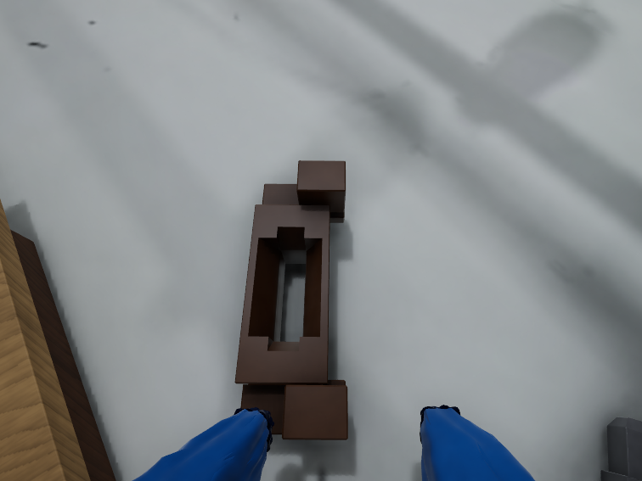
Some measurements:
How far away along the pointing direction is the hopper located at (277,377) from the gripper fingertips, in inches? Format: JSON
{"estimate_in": 0.7}
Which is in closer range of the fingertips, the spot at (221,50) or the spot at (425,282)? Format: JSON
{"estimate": "spot at (425,282)"}
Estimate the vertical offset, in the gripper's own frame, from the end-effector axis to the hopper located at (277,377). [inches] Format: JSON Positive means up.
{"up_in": 0.1}
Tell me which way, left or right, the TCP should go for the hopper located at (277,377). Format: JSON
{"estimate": "left"}
